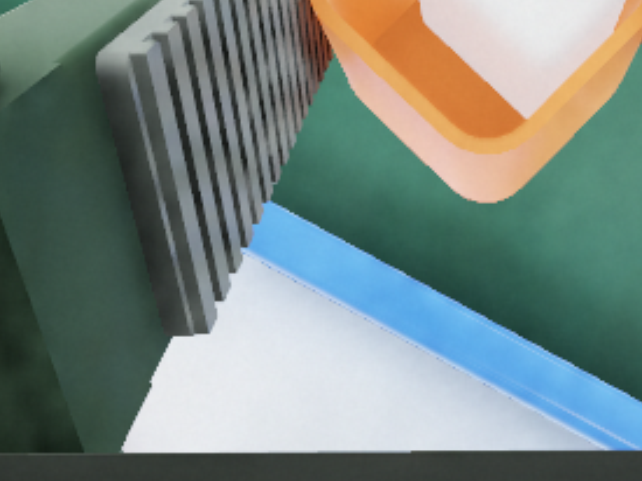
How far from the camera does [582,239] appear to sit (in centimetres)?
19.2

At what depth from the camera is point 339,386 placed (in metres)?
0.188

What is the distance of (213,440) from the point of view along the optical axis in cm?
19.1

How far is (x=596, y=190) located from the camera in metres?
0.193

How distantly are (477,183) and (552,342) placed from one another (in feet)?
0.313

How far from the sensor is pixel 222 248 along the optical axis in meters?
0.068

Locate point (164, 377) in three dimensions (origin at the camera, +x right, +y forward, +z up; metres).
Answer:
(-0.034, 0.195, -0.031)

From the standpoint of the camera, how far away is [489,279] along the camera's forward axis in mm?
195

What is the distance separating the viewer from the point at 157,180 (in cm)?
5.8

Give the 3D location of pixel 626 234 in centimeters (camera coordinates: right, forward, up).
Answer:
(7.3, 19.0, 0.1)

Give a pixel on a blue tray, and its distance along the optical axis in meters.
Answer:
[304, 255], 0.173 meters

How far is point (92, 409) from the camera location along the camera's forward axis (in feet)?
0.172

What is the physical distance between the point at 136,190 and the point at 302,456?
4.0 cm
